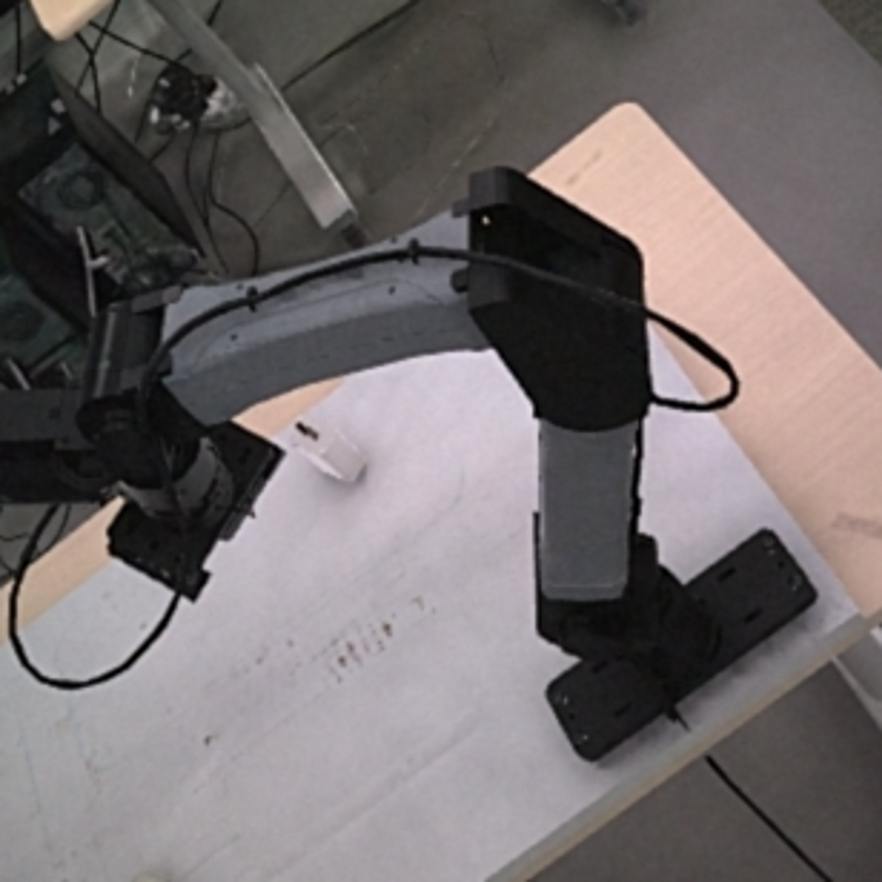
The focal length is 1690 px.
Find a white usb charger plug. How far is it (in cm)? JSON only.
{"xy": [319, 442], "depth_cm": 143.5}
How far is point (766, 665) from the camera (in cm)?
115.6
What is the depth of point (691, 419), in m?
1.306
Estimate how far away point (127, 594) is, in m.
1.532
